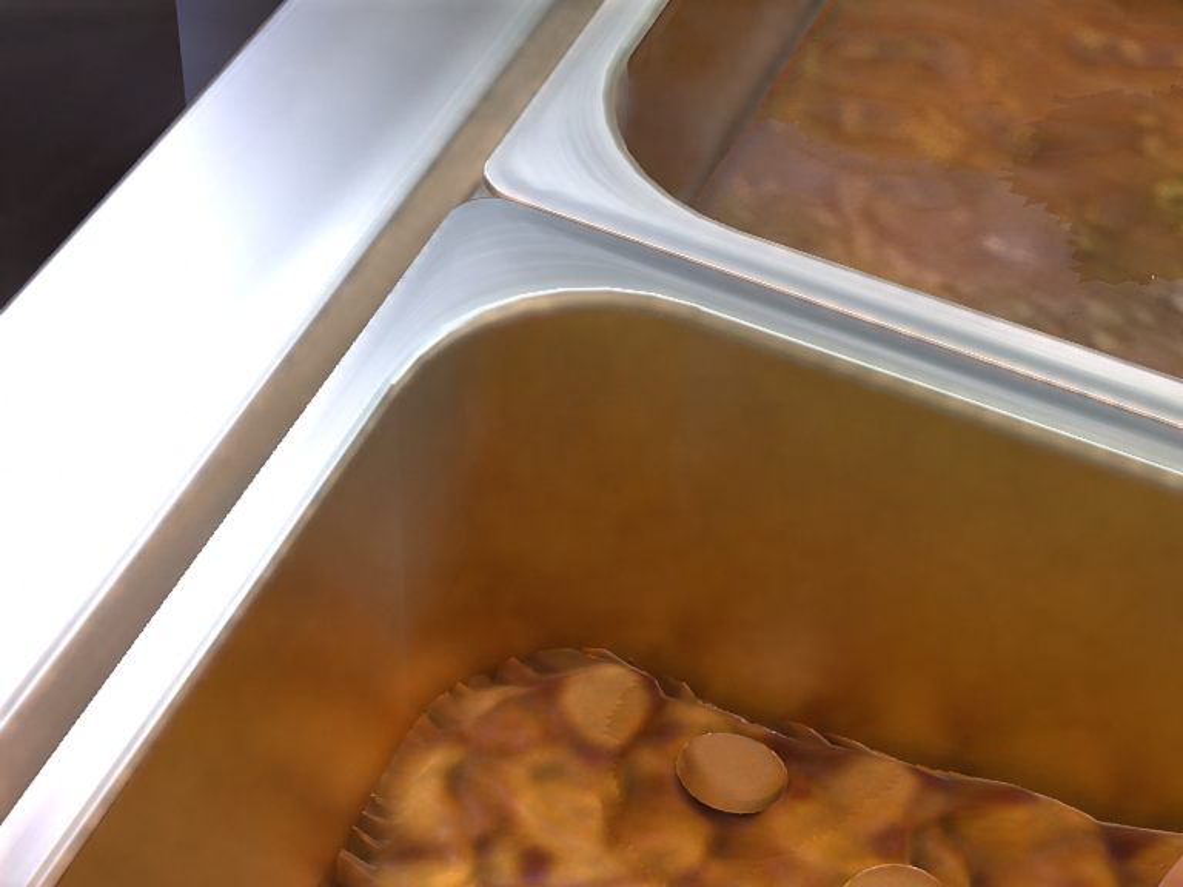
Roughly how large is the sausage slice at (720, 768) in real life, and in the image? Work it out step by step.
Physical size ≈ 2.8 cm
Edge pixels: (679, 755), (785, 790)
Size in pixels = √((785 - 679)² + (790 - 755)²) = 112 px
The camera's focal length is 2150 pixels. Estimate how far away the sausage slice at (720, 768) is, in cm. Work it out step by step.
Distance = focal length × physical size / size in pixels = 2150 × 2.8 / 112 = 53.8 cm
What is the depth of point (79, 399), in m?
0.428
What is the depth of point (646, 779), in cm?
54.0
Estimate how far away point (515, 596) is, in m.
0.541
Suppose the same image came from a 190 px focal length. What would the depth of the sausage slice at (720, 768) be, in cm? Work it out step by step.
Distance = focal length × physical size / size in pixels = 190 × 2.8 / 112 = 4.8 cm
